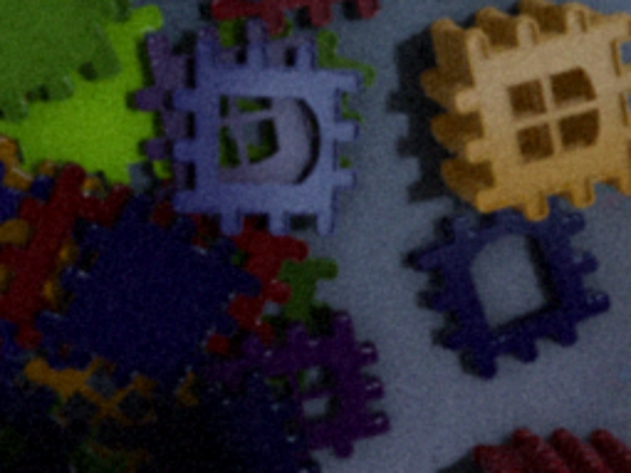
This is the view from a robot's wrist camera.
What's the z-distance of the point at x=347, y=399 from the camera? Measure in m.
0.311 m
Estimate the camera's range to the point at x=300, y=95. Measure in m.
0.289 m
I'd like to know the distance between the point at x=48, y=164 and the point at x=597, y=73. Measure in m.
0.156 m
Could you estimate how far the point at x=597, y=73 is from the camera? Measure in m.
0.277 m
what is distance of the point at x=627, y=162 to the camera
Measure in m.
0.282 m
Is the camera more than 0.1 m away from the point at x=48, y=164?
Yes
